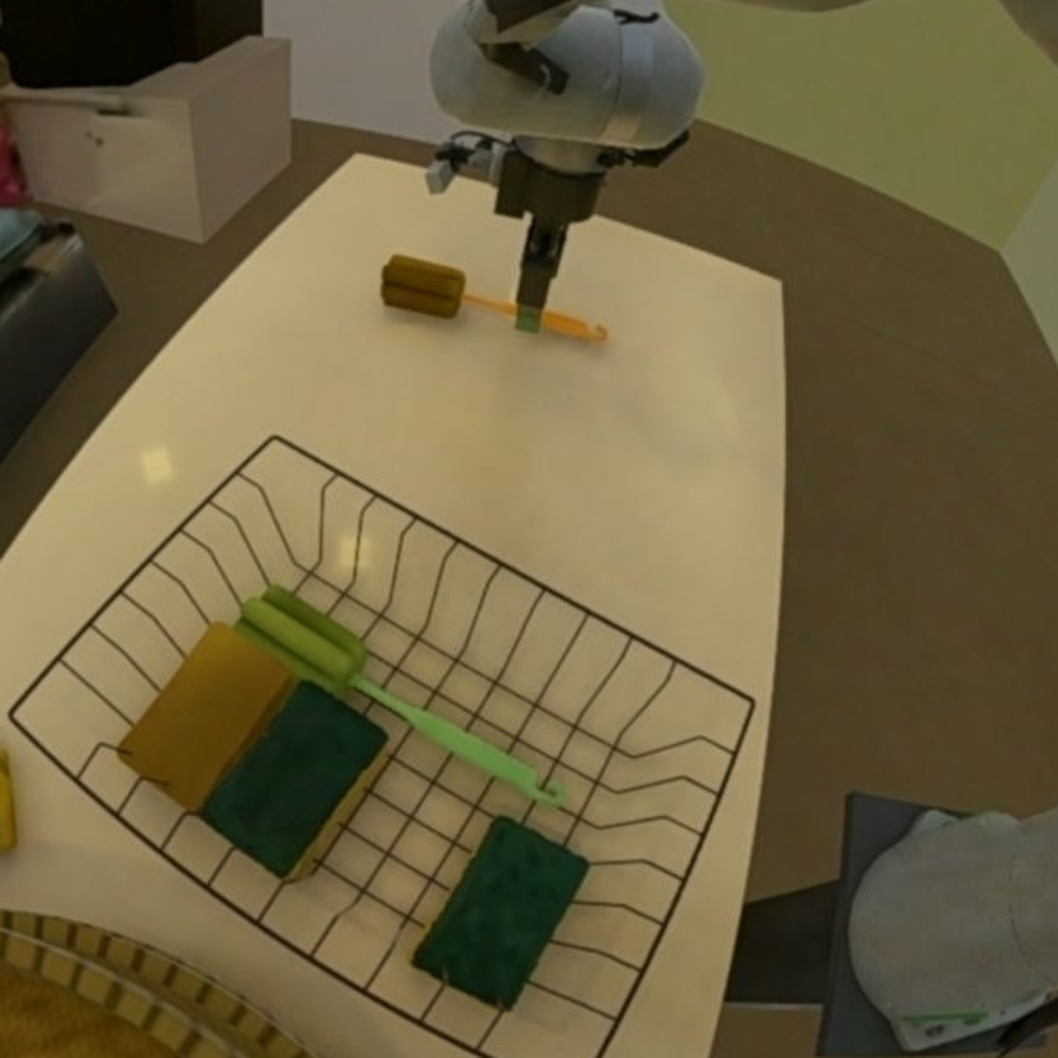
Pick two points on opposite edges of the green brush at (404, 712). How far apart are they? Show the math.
True size ≈ 22.4 cm
Edges: (242, 604), (540, 803)
Size in pixels = √((540 - 242)² + (803 - 604)²) = 358 px
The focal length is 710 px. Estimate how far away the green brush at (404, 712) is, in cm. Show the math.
Distance from the camera = focal length × true size / size in pixels = 710 × 22.4 / 358 = 44.4 cm
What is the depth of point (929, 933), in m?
0.33
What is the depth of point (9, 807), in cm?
35.8
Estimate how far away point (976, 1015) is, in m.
0.29
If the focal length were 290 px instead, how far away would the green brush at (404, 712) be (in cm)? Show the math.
Distance from the camera = focal length × true size / size in pixels = 290 × 22.4 / 358 = 18.1 cm
